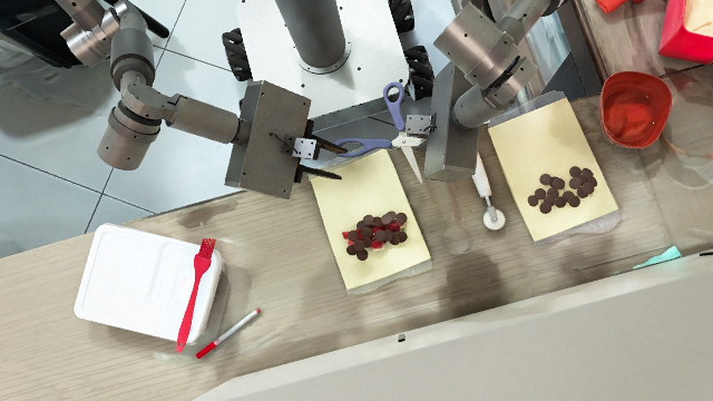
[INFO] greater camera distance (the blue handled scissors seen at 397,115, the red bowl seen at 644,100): red bowl
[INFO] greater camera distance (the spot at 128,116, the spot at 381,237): spot at 381,237
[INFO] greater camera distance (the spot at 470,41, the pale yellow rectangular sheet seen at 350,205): pale yellow rectangular sheet seen at 350,205
